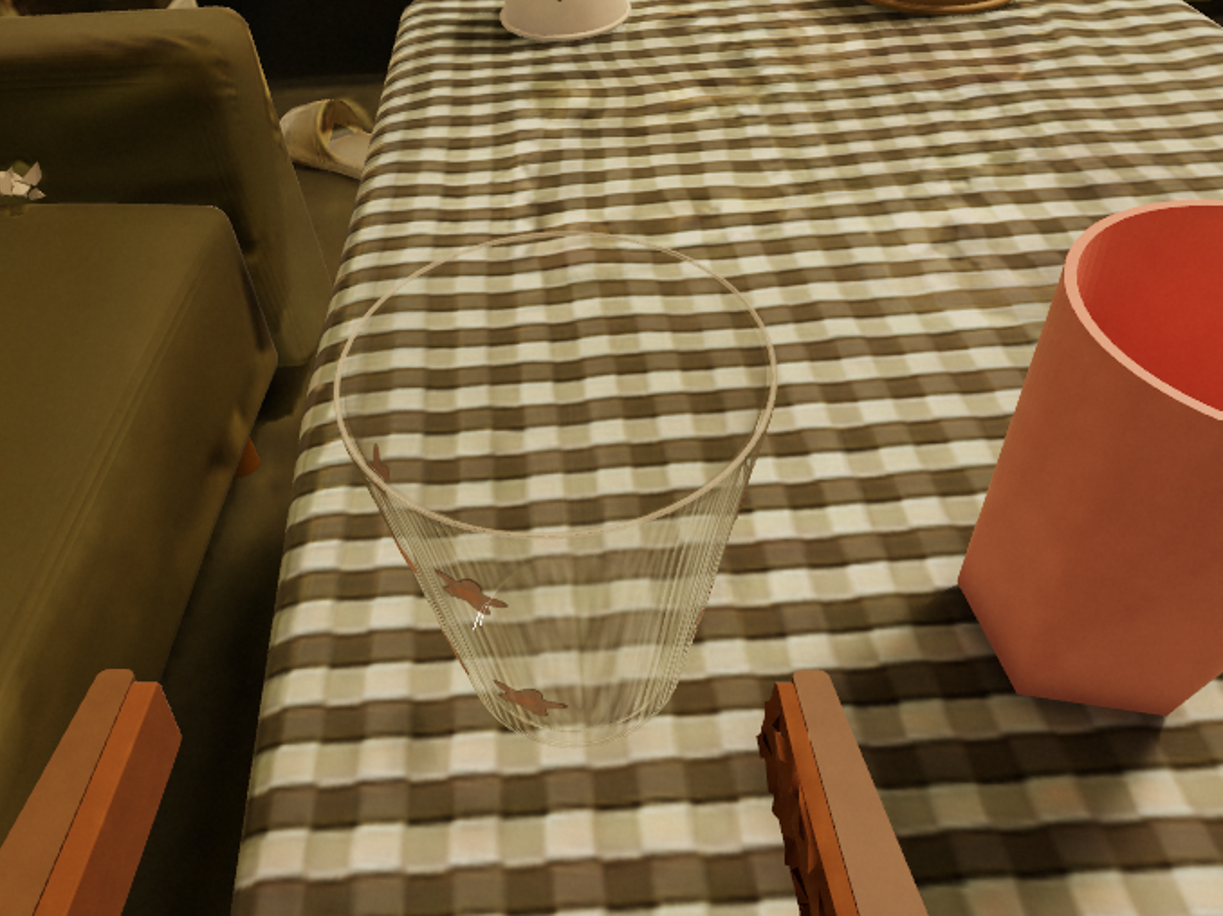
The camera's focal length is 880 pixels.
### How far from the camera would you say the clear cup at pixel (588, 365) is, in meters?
0.195 m

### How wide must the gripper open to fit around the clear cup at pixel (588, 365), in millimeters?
70 mm

